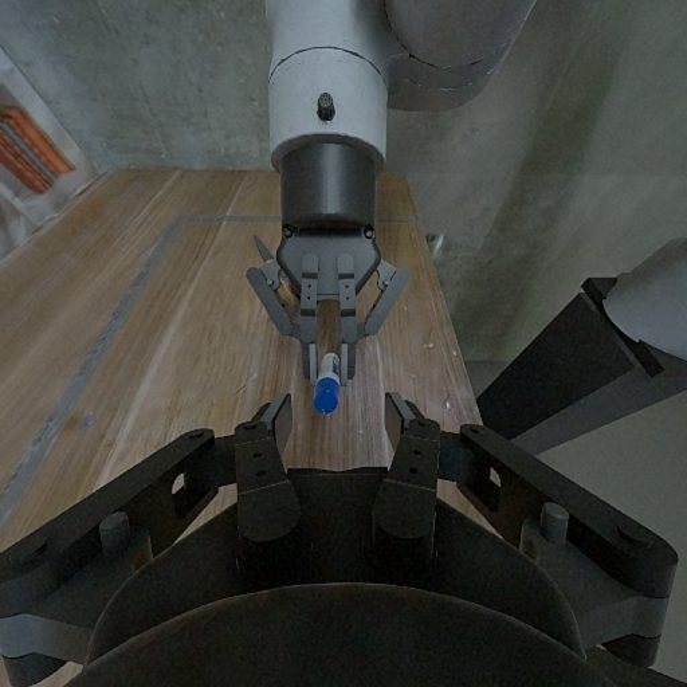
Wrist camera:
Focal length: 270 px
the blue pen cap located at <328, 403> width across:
16 mm
